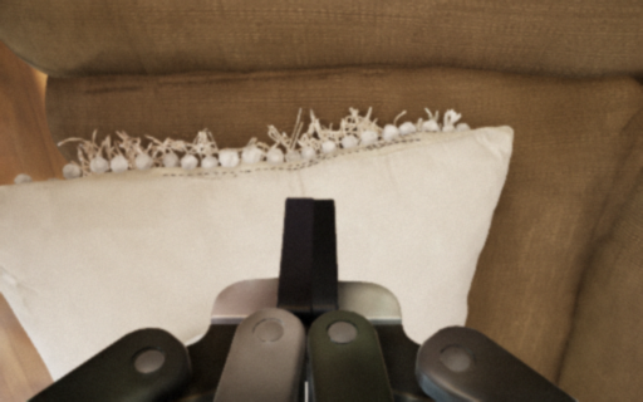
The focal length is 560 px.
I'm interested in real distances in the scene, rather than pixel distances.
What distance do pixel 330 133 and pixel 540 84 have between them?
0.741 ft

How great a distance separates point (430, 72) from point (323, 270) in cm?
47.4

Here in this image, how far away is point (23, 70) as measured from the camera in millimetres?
978

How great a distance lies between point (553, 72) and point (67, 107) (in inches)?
18.98

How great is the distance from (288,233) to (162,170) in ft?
1.24

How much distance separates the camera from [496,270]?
0.65m

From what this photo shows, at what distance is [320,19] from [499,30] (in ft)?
0.55

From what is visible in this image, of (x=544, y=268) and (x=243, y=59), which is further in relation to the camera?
(x=544, y=268)

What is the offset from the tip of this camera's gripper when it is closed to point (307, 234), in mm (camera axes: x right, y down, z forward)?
(0, -1, -19)

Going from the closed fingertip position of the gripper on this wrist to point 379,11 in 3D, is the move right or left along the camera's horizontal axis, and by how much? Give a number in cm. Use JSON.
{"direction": "right", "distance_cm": 5.5}

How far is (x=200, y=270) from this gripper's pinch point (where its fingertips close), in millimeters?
343

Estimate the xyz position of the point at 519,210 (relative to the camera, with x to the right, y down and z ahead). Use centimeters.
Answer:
(21.3, 1.0, 60.2)

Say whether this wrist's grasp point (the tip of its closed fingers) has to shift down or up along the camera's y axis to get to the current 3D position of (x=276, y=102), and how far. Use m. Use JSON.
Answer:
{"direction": "up", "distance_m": 0.103}

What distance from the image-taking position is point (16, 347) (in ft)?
4.40

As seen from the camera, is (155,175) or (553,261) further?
(553,261)

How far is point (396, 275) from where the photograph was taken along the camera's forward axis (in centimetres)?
47.4

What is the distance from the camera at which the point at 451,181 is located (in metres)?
0.49

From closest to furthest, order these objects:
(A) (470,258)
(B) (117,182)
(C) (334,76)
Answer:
(B) (117,182) → (A) (470,258) → (C) (334,76)

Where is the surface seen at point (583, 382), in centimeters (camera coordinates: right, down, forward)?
(32.2, 22.3, 68.5)

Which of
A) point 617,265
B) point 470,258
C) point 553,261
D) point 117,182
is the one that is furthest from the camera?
point 553,261

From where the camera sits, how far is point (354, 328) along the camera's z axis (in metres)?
0.10

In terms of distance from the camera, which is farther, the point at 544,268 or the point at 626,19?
the point at 544,268

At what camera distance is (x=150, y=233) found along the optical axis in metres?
0.46

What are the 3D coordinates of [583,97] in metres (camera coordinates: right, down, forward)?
(0.266, -0.105, 0.566)

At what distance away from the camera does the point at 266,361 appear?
0.292ft

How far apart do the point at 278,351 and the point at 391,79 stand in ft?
1.58

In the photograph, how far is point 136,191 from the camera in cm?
46.4
